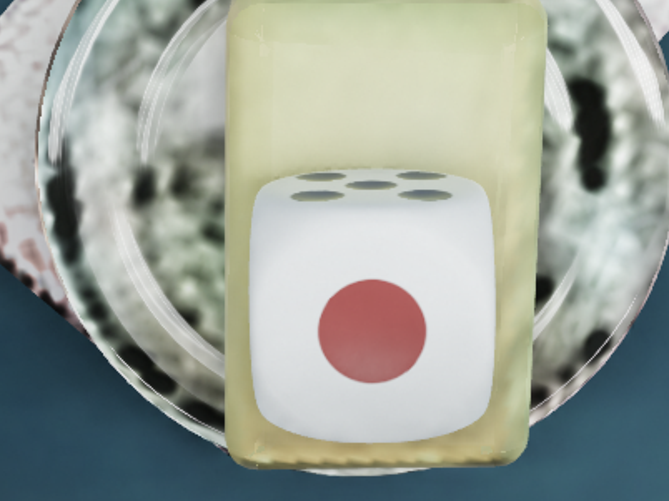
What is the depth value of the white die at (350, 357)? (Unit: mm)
102 millimetres
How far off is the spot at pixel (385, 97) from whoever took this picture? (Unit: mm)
116 millimetres
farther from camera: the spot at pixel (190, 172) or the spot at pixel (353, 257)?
the spot at pixel (190, 172)
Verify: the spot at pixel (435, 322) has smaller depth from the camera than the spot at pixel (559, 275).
yes
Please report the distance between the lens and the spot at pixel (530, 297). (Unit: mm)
121 millimetres
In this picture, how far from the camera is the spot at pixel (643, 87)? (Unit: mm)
132 millimetres
